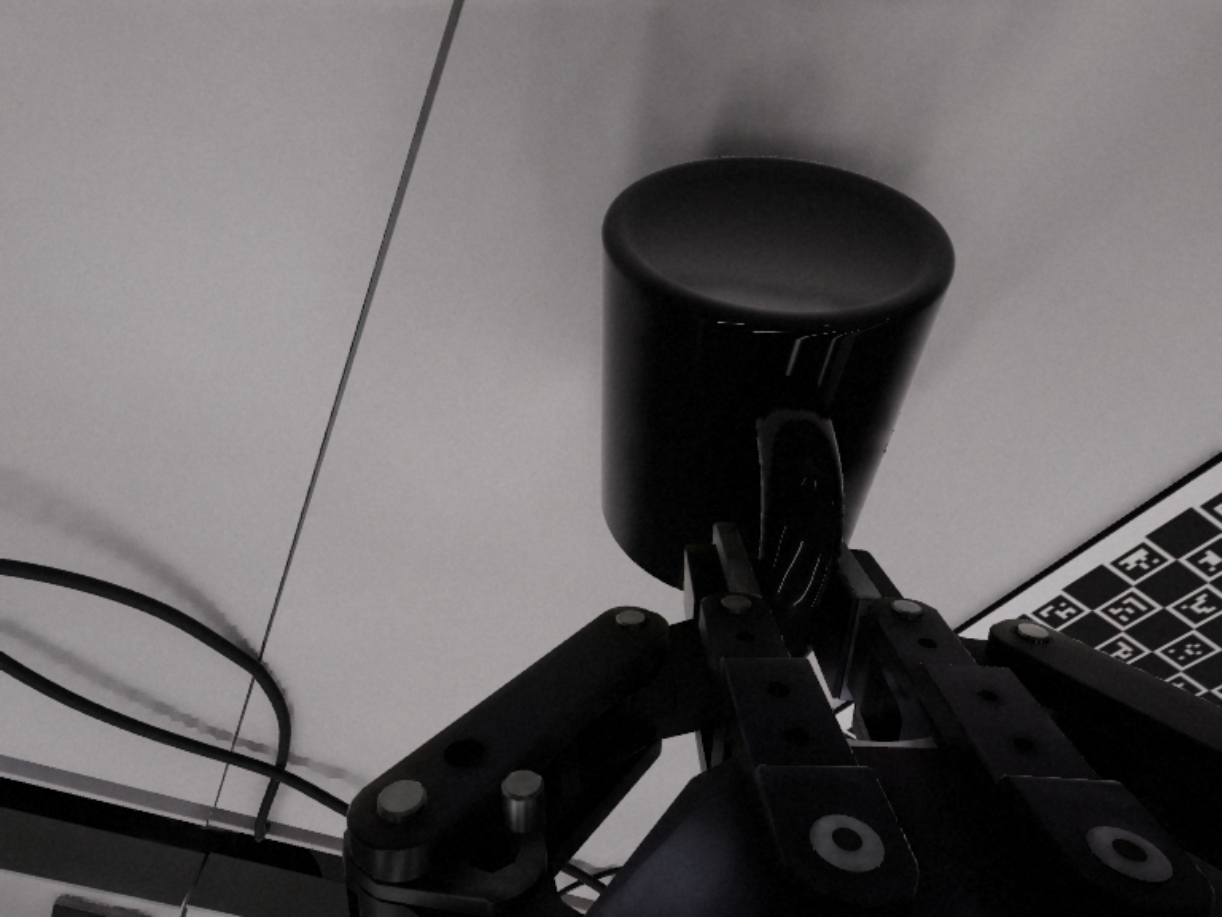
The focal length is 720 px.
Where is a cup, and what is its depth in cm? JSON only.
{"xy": [731, 392], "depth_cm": 15.4}
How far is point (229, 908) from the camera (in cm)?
58.6
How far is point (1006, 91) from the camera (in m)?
0.205
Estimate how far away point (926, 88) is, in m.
0.206
